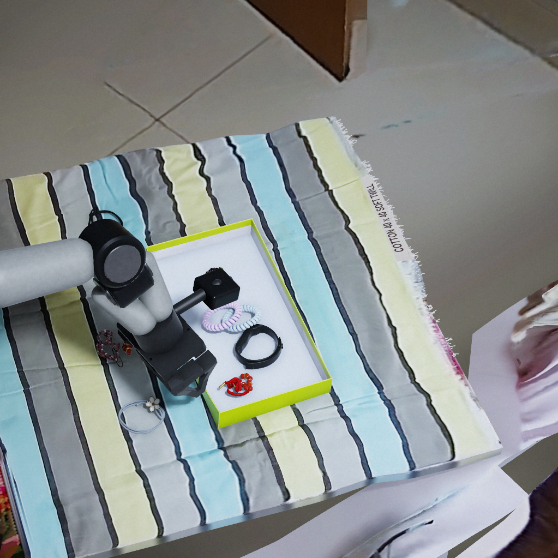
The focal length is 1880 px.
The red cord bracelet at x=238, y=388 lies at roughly 2.36 metres from the camera.
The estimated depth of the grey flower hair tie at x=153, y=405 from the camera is 2.35 metres.
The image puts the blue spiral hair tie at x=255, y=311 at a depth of 2.43 metres.
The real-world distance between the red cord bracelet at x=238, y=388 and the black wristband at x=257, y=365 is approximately 0.04 metres.
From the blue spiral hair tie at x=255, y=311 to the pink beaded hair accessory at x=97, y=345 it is 0.21 metres.
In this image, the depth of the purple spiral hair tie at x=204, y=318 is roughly 2.43 metres.
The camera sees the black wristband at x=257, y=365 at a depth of 2.38 metres.
